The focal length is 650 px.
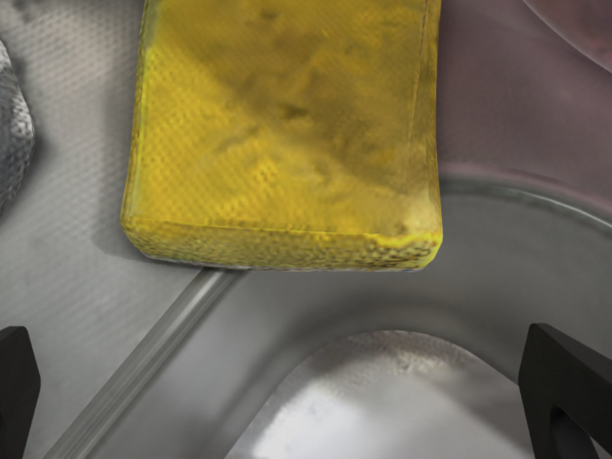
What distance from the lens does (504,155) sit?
18.4cm

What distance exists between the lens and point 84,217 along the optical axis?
0.580ft

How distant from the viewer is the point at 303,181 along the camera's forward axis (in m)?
0.154

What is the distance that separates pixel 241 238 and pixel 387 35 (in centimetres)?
6.7

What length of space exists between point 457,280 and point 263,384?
0.320ft

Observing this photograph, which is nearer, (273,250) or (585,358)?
(585,358)

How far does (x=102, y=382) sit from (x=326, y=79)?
0.095 meters

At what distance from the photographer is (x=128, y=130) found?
7.32 inches

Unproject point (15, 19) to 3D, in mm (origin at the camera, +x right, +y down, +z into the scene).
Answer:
(-89, -65, 199)

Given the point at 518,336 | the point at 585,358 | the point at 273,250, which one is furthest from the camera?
the point at 518,336

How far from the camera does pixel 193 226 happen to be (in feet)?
0.500

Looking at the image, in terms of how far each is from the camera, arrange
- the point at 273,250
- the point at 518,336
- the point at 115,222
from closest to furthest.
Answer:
the point at 273,250 → the point at 115,222 → the point at 518,336

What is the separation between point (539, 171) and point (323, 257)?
71 millimetres

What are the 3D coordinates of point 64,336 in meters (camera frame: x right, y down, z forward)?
(-0.062, 0.027, 0.166)

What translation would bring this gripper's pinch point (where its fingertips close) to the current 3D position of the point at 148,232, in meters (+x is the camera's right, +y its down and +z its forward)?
(-0.033, -0.021, 0.037)

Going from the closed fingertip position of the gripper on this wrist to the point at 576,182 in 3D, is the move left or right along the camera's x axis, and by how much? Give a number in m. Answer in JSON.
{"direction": "right", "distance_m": 0.081}

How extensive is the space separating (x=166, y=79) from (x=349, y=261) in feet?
0.211

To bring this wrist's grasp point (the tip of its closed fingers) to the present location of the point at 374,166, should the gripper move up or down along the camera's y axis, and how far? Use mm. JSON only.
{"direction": "up", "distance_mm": 37}

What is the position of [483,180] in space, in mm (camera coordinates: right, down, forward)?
(50, -14, 182)

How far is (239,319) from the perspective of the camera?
0.201 m

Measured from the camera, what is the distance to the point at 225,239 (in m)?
0.153

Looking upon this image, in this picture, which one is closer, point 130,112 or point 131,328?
point 131,328

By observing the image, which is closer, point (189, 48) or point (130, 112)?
point (189, 48)

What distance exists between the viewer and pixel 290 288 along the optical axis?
0.218 meters

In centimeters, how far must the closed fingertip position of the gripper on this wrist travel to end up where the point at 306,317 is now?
14.8

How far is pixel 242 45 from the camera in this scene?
0.165 metres
